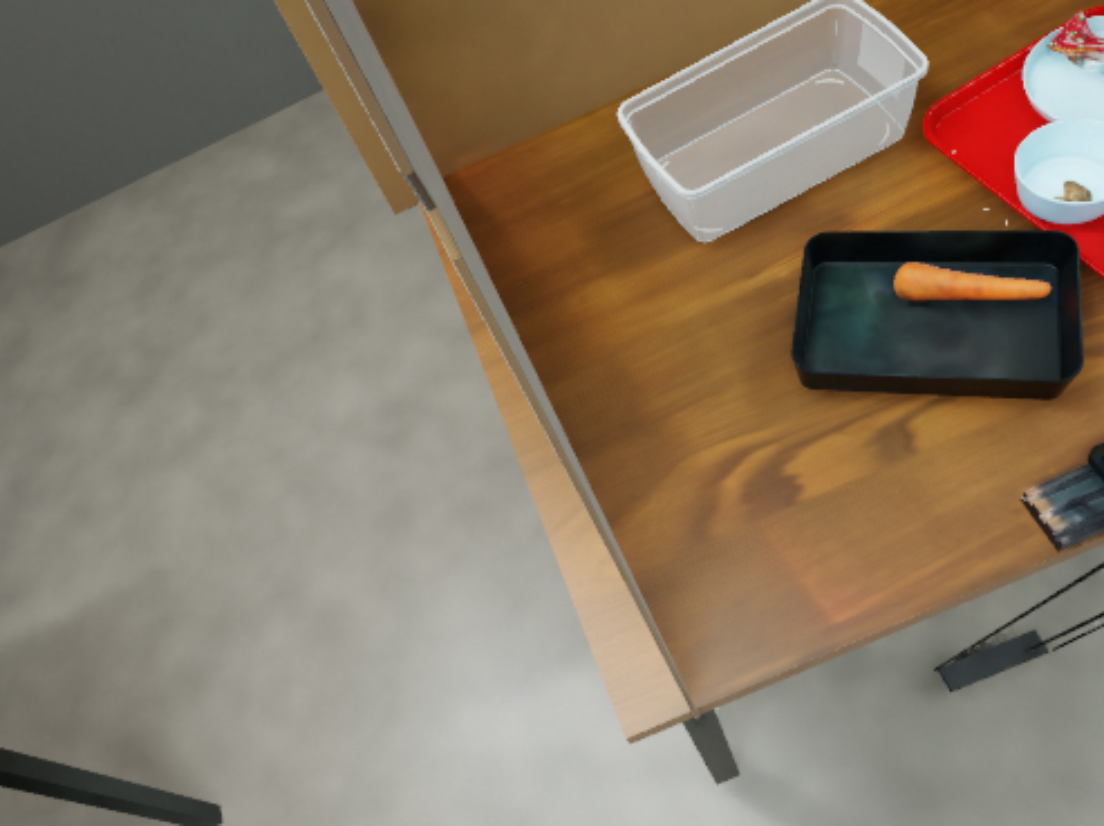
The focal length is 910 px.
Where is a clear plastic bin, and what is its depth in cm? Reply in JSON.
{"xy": [746, 137], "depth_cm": 114.4}
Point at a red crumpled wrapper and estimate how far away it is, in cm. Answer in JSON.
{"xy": [1089, 50], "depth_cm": 104.4}
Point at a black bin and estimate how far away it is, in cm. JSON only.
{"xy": [843, 292], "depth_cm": 100.7}
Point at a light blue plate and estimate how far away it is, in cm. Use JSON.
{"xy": [1071, 83], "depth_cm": 105.7}
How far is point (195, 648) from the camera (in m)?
1.909
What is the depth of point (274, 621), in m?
1.893
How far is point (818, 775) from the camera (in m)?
1.501
